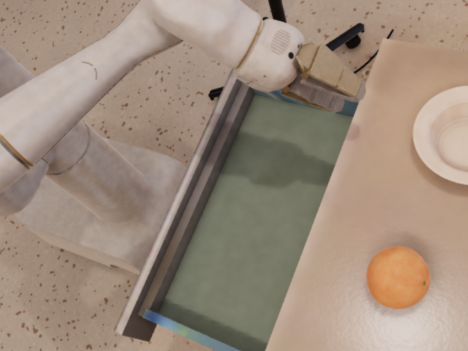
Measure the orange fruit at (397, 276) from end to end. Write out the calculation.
True span ≈ 7.8 cm
Opposite edges: (388, 247), (408, 307)
Span in pixels = √((408 − 388)² + (307 − 247)²) = 63 px
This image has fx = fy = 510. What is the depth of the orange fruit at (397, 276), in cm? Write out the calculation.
Depth = focal length × true span ÷ span in pixels = 510 × 7.8 ÷ 63 = 63.1 cm
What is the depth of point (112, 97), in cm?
203.8
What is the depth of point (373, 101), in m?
0.814
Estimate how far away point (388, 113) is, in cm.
79.9
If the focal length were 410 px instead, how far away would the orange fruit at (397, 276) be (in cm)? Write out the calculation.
Depth = focal length × true span ÷ span in pixels = 410 × 7.8 ÷ 63 = 50.8 cm
